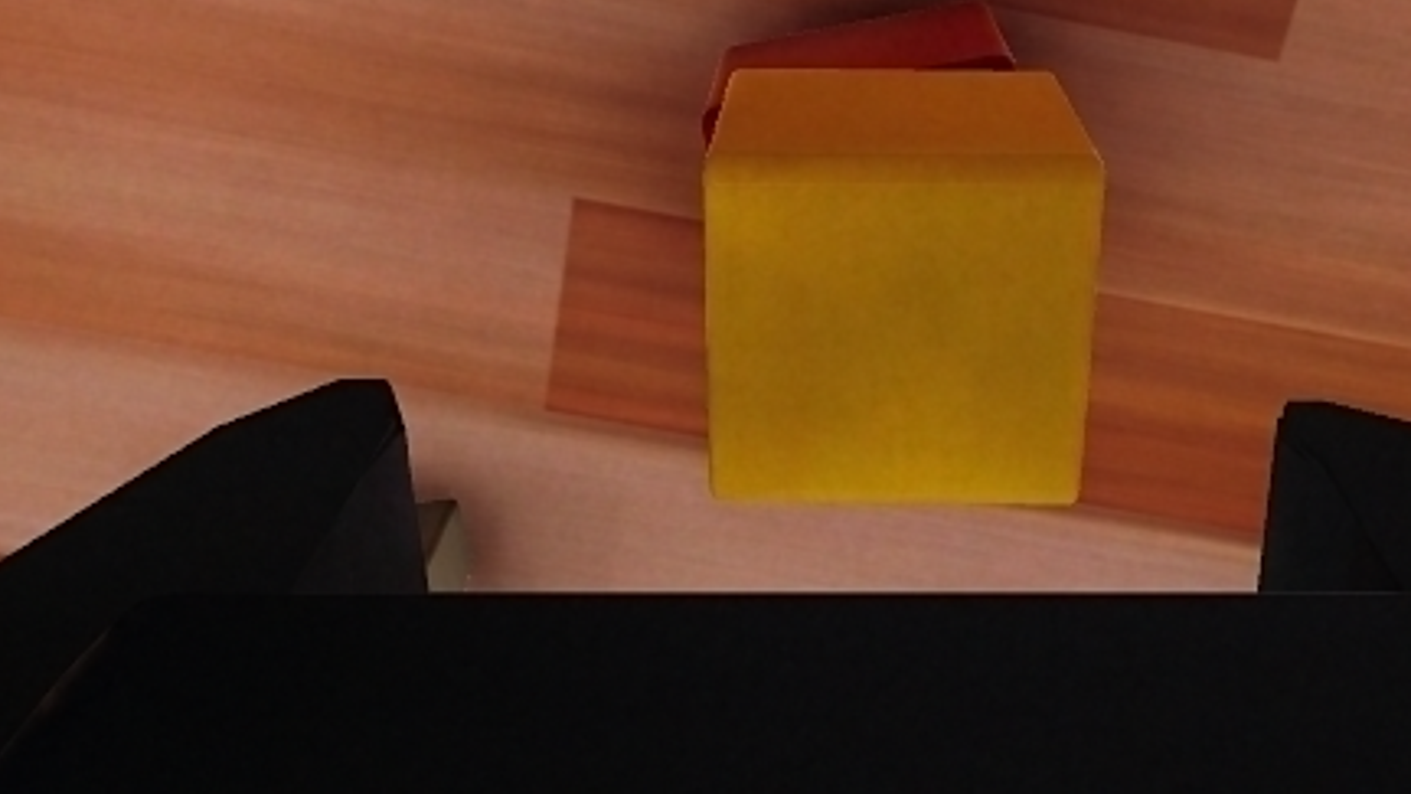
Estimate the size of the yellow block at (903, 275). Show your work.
True size: about 3.8 cm
Opposite edges: (903, 68), (903, 503)
Apparent size = 503 - 68 = 435 px
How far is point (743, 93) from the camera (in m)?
0.124
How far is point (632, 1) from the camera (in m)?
0.162
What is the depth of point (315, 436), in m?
0.085
